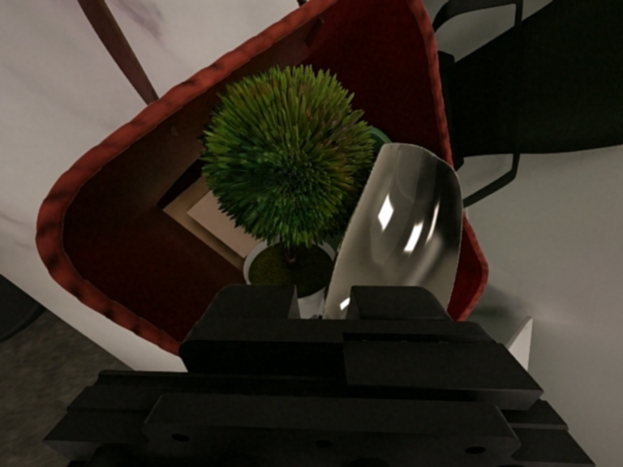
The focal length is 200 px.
- Could you check if the green spiky plant ball @ (285, 121) is closer to the camera than 2 inches? (yes/no)
- No
- Find the distance between the point at (135, 171) and the camera.
- Approx. 4.2 inches
- How far does the point at (10, 163) lie from the point of view of this shot?
- Approx. 6.8 inches
